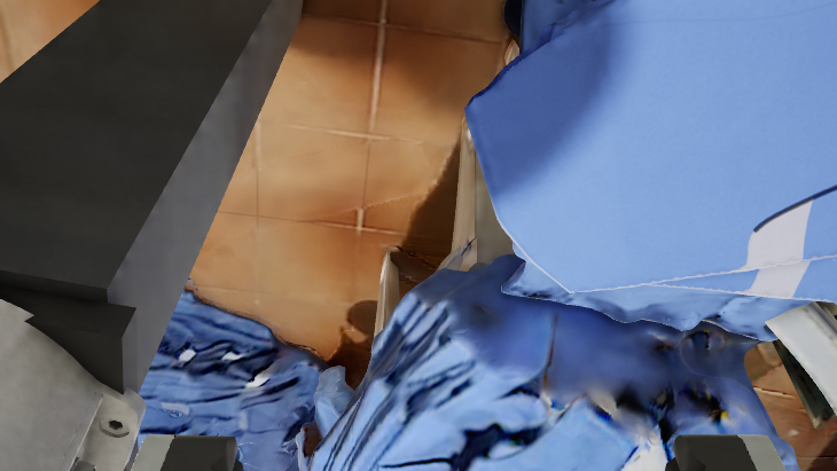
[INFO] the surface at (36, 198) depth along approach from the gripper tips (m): 0.26
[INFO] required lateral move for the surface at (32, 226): left
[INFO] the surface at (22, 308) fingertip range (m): 0.31
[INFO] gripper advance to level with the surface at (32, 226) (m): 0.24
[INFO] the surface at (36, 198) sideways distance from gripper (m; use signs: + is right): -0.23
